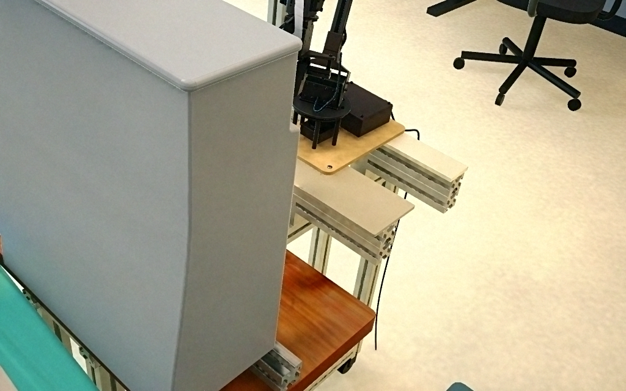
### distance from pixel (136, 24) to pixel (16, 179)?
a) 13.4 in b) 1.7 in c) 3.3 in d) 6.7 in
a

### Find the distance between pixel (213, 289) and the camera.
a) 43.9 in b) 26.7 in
b

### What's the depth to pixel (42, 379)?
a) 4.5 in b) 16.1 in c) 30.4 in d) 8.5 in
c

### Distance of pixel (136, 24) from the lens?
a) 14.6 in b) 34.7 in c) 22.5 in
c

